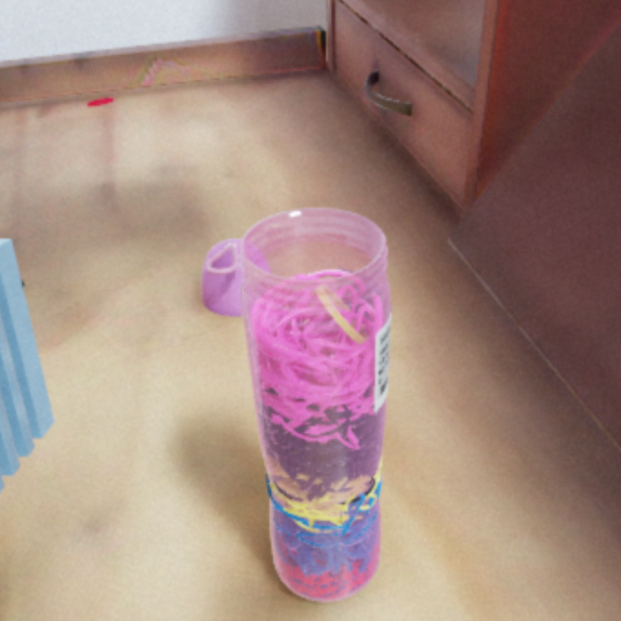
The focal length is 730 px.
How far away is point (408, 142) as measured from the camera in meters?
0.501

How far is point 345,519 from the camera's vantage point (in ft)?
0.661

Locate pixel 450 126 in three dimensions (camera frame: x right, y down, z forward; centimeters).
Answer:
(8.1, -10.5, 43.1)

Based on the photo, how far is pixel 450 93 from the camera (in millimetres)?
427

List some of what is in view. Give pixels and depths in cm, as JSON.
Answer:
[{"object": "plastic bottle", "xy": [303, 361], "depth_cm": 16.5}]

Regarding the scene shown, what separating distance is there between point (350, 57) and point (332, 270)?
0.445 m

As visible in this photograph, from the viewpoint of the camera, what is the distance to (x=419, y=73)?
46.4 cm

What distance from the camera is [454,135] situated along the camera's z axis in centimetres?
42.8

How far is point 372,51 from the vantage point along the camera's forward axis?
1.779ft

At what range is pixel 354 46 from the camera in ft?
1.906

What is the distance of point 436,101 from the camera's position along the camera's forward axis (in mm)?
446

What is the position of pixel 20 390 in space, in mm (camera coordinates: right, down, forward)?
(-34, 10, 88)
